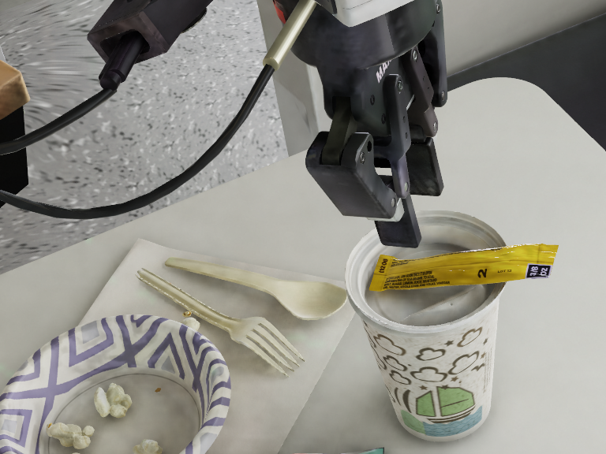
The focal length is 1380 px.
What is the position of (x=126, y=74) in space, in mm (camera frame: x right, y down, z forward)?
(-79, -68, 617)

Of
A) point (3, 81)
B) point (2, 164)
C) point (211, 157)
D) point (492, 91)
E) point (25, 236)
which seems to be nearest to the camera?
point (211, 157)

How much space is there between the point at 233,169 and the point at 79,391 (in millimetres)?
1341

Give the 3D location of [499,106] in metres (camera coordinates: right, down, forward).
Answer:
(0.150, -0.092, 1.052)

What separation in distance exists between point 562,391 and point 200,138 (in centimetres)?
151.2

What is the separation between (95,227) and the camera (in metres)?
2.172

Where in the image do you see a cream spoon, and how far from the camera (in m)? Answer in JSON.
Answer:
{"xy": [293, 292], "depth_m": 0.930}

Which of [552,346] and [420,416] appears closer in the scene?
[420,416]

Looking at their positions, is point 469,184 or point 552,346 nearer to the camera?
point 552,346

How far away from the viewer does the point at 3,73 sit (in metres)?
1.185

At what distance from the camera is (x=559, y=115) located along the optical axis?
103.3cm

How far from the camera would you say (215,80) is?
241.2 centimetres

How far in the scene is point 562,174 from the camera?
3.232 feet

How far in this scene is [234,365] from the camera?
899 mm

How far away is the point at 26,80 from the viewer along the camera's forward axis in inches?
98.50

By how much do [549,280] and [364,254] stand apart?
17.8 cm

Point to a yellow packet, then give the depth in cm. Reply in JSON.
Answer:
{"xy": [532, 268], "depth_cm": 73.7}

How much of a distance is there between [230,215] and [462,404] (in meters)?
0.278

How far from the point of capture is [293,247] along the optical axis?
97.5cm

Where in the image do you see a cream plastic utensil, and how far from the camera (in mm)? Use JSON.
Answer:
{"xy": [189, 303], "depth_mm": 943}
